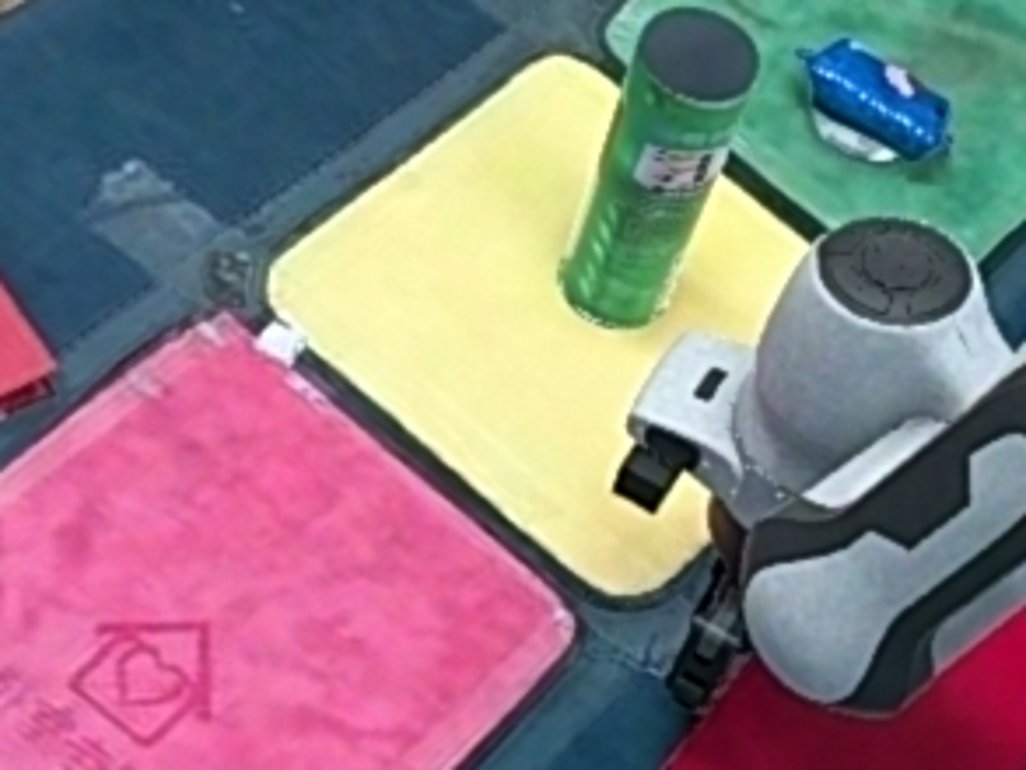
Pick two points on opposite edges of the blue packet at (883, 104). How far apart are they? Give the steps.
Actual size: about 11.8 cm
Endpoints: (795, 52), (952, 145)
Size in the image = sqrt((952 - 795)^2 + (145 - 52)^2) = 182 px
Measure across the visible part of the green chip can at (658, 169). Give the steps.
Actual size: about 6.3 cm
Endpoints: (602, 150), (713, 188)
Size in the image = sqrt((713 - 602)^2 + (188 - 150)^2) = 117 px
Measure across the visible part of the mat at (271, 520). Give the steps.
Actual size: about 29.5 cm
Endpoints: (73, 340), (472, 703)
Size in the image = sqrt((472 - 73)^2 + (703 - 340)^2) = 539 px
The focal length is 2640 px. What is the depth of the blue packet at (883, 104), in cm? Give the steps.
Depth = focal length * actual size / size in the image = 2640 * 11.8 / 182 = 171.2 cm
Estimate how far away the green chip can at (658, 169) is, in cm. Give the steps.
Depth = focal length * actual size / size in the image = 2640 * 6.3 / 117 = 142.2 cm
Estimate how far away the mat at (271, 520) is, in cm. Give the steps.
Depth = focal length * actual size / size in the image = 2640 * 29.5 / 539 = 144.5 cm
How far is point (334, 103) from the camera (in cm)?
156.1
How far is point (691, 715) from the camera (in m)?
1.382
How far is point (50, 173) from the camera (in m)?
1.478
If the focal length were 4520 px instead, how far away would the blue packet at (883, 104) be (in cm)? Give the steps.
Depth = focal length * actual size / size in the image = 4520 * 11.8 / 182 = 293.1 cm
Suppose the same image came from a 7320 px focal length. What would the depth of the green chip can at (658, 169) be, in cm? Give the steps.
Depth = focal length * actual size / size in the image = 7320 * 6.3 / 117 = 394.2 cm
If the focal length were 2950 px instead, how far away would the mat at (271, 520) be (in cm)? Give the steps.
Depth = focal length * actual size / size in the image = 2950 * 29.5 / 539 = 161.5 cm
